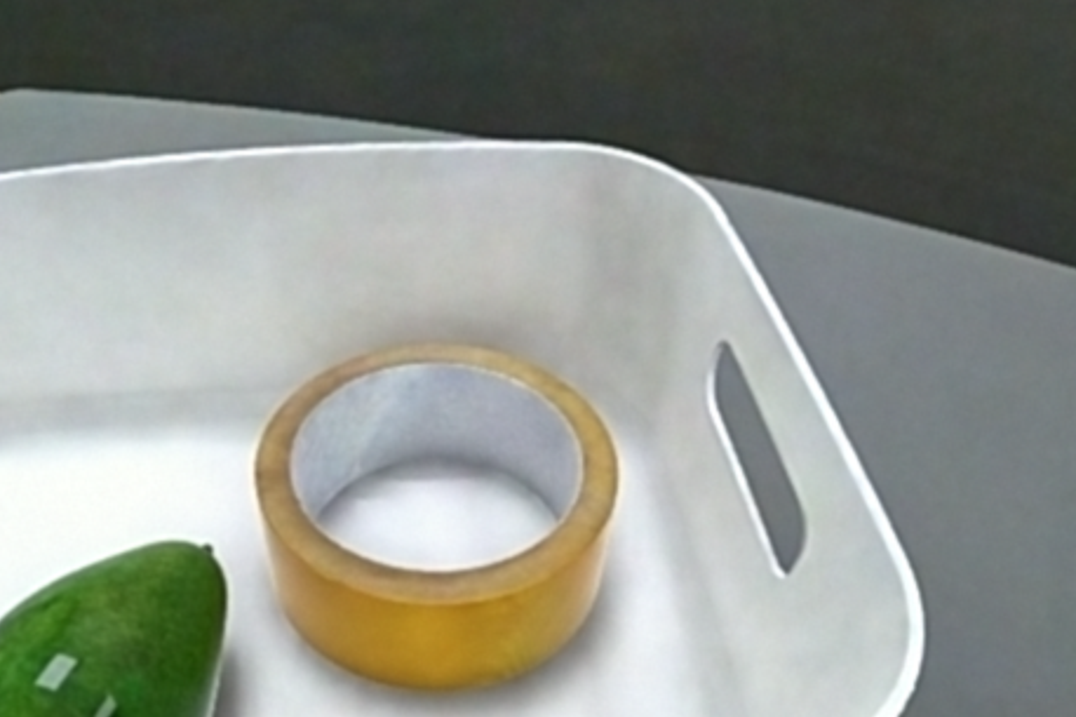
**Question:** How wide should I open the fingers to get around the yellow tape roll? I need it in cm. Number only.
**Answer:** 8.7

**Question:** I want to know how far the yellow tape roll is from the camera. I need it in cm. Number only.
**Answer:** 23.8

